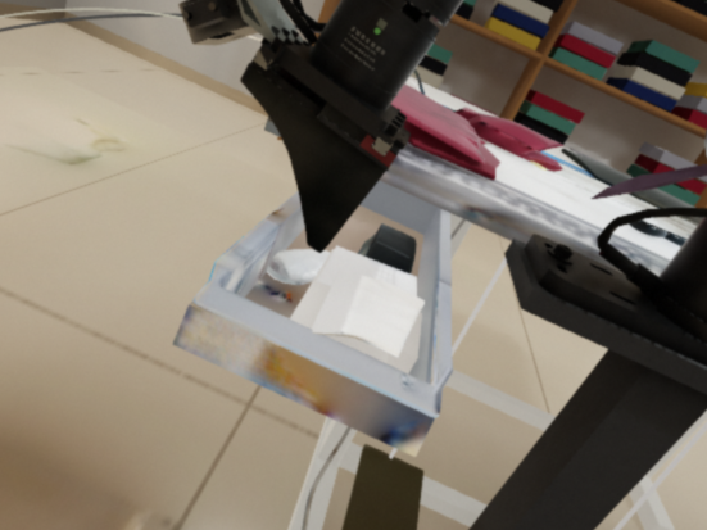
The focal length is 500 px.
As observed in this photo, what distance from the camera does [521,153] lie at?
0.74 m

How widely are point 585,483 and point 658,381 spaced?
0.270ft

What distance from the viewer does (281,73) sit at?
0.971 feet

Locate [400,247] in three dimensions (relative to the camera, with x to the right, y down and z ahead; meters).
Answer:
(0.039, -0.015, 0.410)

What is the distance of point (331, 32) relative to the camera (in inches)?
10.99

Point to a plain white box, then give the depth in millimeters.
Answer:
(358, 313), 242 millimeters

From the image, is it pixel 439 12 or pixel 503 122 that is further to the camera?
pixel 503 122

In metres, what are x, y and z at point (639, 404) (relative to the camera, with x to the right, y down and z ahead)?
(0.163, 0.080, 0.288)

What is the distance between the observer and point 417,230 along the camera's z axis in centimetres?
52.6

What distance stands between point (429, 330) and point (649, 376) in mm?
125

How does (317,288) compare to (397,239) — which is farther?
(397,239)

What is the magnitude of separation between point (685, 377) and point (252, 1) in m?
0.30

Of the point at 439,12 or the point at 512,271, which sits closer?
the point at 439,12

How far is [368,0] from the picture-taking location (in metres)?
0.27

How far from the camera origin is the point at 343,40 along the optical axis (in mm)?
274

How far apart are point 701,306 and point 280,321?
0.21 meters

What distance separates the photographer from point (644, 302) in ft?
0.92

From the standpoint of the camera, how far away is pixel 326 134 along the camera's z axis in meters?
0.29
